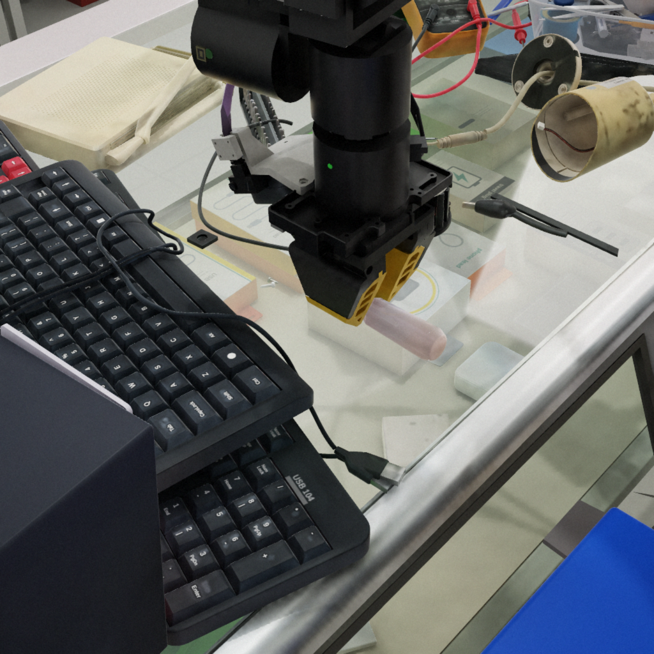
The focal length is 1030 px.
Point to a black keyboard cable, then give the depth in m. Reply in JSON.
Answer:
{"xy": [105, 253], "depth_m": 0.684}

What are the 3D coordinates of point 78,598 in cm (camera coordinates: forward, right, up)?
(43.3, -10.4, -11.4)

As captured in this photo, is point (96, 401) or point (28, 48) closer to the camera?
point (96, 401)

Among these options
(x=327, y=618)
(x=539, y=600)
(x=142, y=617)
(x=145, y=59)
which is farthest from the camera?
(x=145, y=59)

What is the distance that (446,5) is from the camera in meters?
1.015

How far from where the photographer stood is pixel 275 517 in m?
0.578

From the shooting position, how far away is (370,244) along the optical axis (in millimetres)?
600

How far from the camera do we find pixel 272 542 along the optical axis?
56.6cm

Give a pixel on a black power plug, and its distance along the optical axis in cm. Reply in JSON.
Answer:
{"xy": [506, 209], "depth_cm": 80.8}

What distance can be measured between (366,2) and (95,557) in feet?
0.950

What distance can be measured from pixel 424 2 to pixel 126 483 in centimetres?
72.4

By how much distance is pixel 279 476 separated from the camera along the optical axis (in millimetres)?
599

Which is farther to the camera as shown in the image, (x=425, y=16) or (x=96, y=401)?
(x=425, y=16)

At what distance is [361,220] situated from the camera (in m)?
0.607

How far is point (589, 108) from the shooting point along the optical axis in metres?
0.881

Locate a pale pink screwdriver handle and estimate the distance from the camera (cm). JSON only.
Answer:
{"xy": [420, 340], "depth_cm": 65.0}

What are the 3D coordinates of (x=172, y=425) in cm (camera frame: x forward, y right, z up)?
(57.4, -8.6, -5.5)

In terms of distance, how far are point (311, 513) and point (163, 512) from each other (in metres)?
0.083

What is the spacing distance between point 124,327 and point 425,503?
0.212 metres

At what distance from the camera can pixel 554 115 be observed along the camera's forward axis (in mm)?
872
